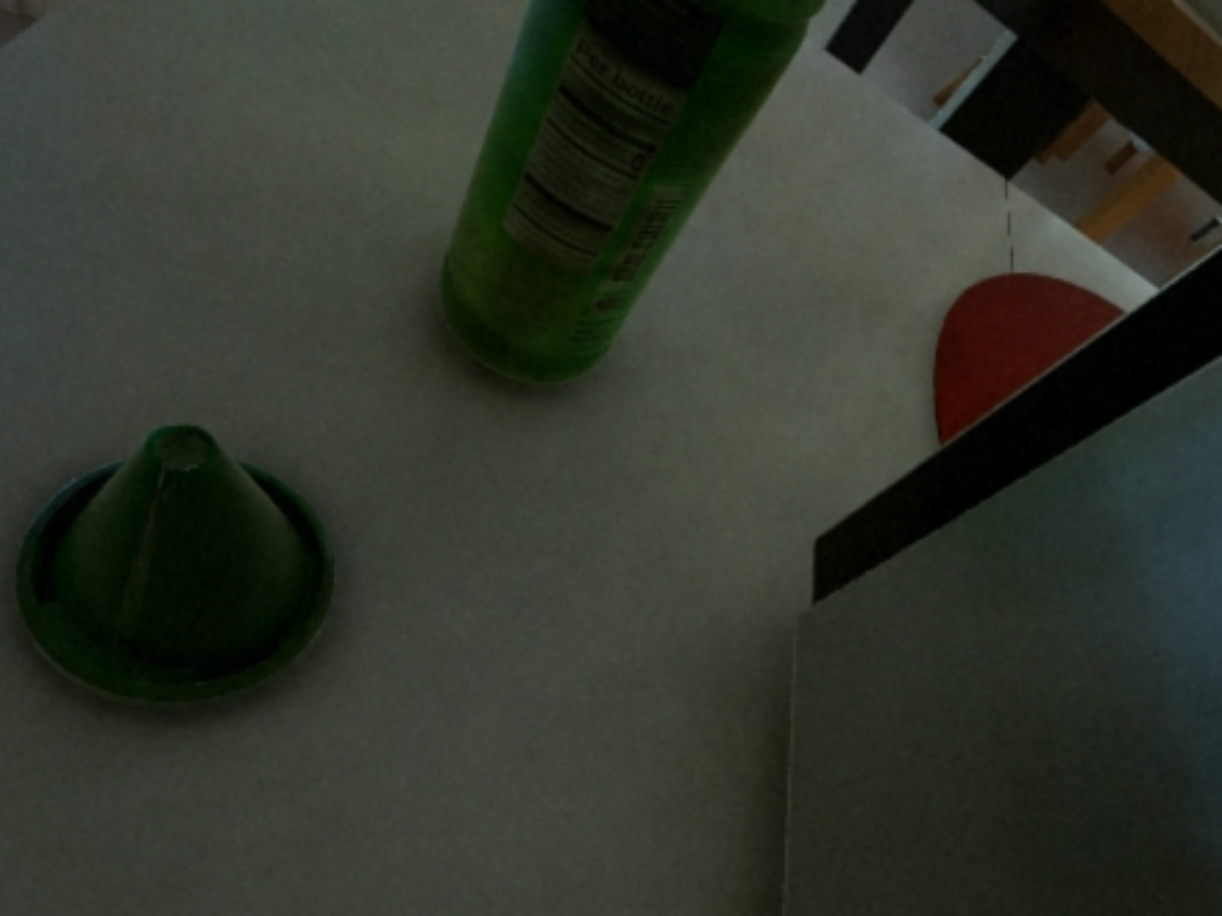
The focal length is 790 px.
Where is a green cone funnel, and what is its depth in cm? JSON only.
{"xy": [199, 641], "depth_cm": 18.8}
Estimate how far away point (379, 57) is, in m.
0.33
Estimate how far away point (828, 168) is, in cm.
46.4
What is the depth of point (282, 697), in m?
0.21
